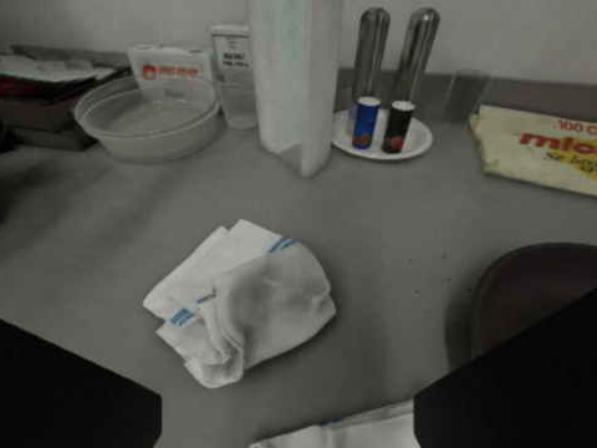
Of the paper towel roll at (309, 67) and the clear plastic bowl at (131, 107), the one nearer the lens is the paper towel roll.
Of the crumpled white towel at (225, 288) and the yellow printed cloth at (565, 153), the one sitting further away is the yellow printed cloth.
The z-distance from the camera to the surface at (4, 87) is 0.534 metres.
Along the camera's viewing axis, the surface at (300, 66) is 0.363 metres out.
